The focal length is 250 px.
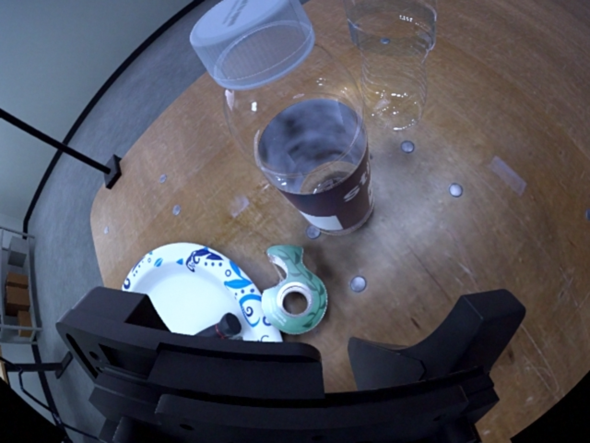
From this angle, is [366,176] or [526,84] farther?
[526,84]

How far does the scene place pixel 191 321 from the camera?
0.249 metres

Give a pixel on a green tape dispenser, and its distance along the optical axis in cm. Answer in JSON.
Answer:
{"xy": [288, 257], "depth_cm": 20.7}

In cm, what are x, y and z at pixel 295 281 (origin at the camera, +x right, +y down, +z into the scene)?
(0.0, 4.8, 19.8)

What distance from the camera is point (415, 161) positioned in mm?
221

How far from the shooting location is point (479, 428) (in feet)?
0.436

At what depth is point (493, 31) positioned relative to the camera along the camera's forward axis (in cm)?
22.2

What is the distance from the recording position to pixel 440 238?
0.197 metres

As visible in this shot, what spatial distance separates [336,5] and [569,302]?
528 mm

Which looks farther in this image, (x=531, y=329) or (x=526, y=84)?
(x=526, y=84)

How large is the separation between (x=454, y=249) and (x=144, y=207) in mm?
382

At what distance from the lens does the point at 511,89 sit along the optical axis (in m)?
0.200

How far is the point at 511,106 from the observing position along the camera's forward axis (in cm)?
19.7

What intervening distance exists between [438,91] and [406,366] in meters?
0.280

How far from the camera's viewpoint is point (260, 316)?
20.9 cm

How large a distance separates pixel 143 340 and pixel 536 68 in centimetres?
45.7

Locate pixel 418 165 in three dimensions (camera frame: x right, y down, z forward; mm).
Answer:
(117, -53, 219)
